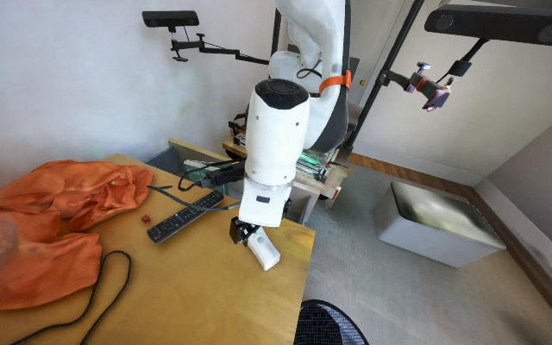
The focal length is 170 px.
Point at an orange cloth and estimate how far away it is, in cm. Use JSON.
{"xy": [40, 210], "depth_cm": 36.5}
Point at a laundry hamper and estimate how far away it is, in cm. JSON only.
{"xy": [361, 335], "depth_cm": 62.8}
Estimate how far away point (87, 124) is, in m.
0.607
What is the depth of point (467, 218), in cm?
126.0
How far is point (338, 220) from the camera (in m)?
1.528
